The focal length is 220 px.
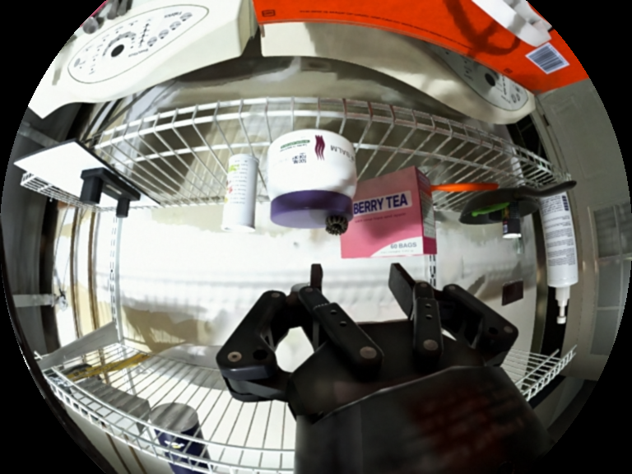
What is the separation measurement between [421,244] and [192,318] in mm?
507

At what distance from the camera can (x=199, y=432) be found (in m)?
0.208

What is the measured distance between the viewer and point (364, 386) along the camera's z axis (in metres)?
0.060

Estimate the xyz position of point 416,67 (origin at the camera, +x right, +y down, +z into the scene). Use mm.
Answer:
(177, -296, 273)

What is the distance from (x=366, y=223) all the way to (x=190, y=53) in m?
0.406

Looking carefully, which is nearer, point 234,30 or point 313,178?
point 313,178

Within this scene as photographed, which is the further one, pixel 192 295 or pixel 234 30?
pixel 192 295

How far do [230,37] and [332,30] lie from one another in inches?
6.68

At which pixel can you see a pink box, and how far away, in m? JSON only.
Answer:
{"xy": [404, 210], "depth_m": 0.280}

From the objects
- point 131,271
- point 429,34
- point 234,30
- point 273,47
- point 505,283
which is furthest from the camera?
point 505,283

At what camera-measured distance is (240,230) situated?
0.266 meters

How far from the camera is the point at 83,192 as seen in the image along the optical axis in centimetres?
18.5

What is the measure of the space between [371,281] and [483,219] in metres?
0.338

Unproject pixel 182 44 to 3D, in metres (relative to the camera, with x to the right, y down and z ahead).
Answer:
(-0.207, -0.299, 0.197)

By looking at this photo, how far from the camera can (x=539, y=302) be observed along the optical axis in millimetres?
504

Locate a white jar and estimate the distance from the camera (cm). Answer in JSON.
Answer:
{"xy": [295, 163], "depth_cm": 19.3}

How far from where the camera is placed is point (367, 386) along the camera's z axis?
60 millimetres

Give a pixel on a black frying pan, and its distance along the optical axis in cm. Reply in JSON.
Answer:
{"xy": [467, 216], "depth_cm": 44.0}

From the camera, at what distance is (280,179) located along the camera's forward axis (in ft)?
0.658

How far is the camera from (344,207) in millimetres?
204
